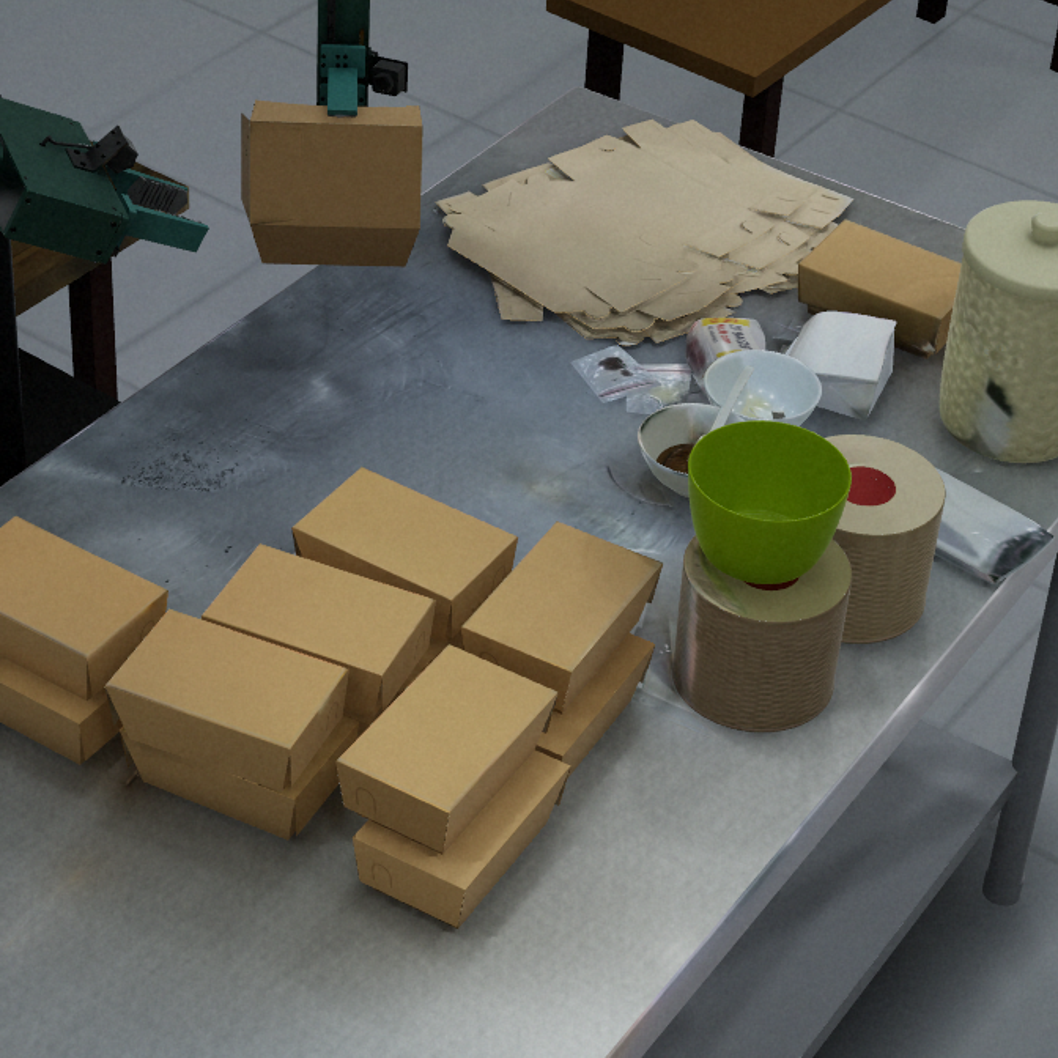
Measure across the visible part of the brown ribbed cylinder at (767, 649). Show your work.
Actual span ≈ 12.2 cm
Edge pixels: (677, 634), (837, 661)
Span in pixels = sqrt((837 - 677)^2 + (661 - 634)^2) = 162 px
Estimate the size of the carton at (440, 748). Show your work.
Actual span ≈ 15.1 cm
Edge pixels: (375, 823), (510, 670)
Span in pixels = sqrt((510 - 375)^2 + (823 - 670)^2) = 204 px
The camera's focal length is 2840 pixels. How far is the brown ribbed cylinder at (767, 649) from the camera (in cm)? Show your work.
Distance from the camera = focal length * actual span / span in pixels = 2840 * 12.2 / 162 = 213.9 cm
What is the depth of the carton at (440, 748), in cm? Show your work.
Distance from the camera = focal length * actual span / span in pixels = 2840 * 15.1 / 204 = 210.2 cm
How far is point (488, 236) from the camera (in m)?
2.628
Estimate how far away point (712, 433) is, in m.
2.124
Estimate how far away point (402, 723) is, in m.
1.966
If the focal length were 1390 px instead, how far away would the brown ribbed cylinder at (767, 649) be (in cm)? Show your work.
Distance from the camera = focal length * actual span / span in pixels = 1390 * 12.2 / 162 = 104.7 cm
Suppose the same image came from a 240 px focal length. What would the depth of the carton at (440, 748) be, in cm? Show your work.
Distance from the camera = focal length * actual span / span in pixels = 240 * 15.1 / 204 = 17.8 cm
